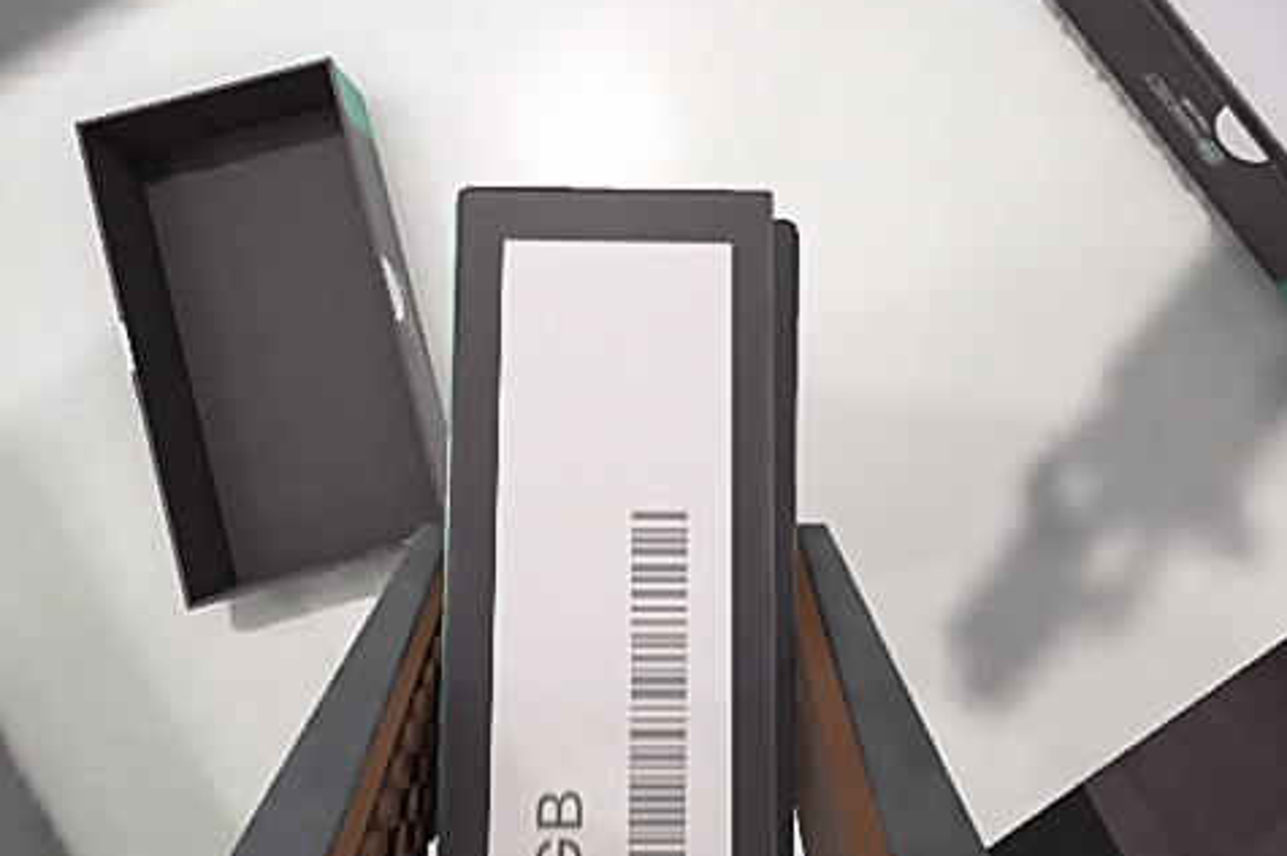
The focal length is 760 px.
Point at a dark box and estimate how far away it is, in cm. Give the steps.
Position in the image: (592, 440)
Edges: (441, 670), (774, 670)
Size in the image = 774 - 441 = 333 px
Real size ≈ 3.7 cm
Depth = focal length * real size / size in the image = 760 * 3.7 / 333 = 8.4 cm
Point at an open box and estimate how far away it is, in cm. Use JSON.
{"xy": [1261, 50], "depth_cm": 33.5}
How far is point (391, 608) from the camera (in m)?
0.090
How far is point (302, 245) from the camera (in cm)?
34.0
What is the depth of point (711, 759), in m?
0.084
